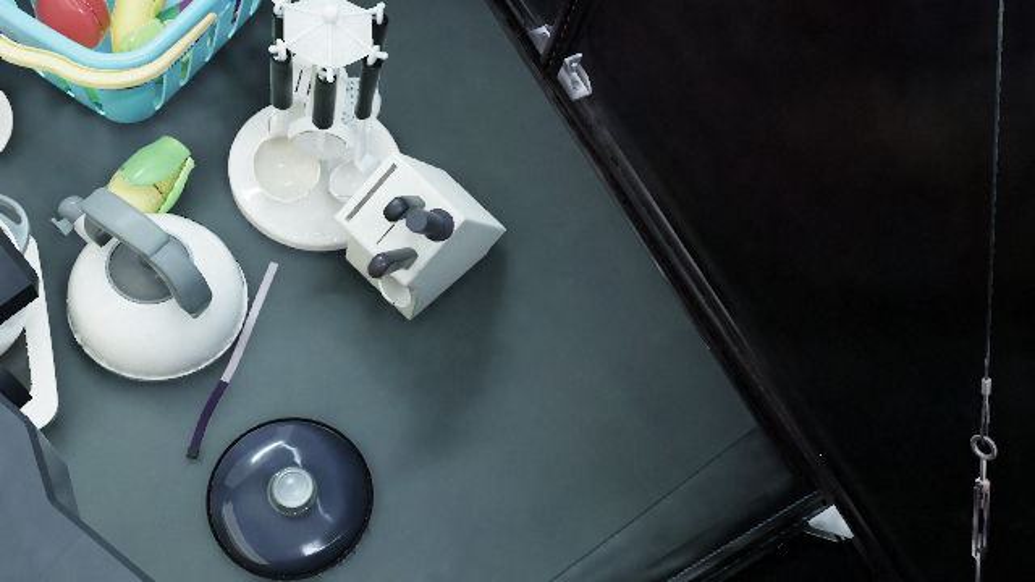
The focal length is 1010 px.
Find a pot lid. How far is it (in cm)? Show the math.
Location: (280, 472)
Edges: (229, 559), (349, 439)
Size in the image = √((349 − 229)² + (559 − 439)²) = 170 px
Actual size ≈ 11.5 cm
Depth = focal length × actual size ÷ size in the image = 1010 × 11.5 ÷ 170 = 68.3 cm
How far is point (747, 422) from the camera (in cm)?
82.6
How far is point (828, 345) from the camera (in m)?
0.746
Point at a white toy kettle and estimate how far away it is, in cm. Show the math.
Location: (102, 312)
Edges: (66, 296), (239, 266)
Size in the image = √((239 − 66)² + (296 − 266)²) = 176 px
Actual size ≈ 11.9 cm
Depth = focal length × actual size ÷ size in the image = 1010 × 11.9 ÷ 176 = 68.3 cm
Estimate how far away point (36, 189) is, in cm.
77.4
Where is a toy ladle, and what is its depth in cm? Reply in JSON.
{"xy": [277, 160], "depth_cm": 78.2}
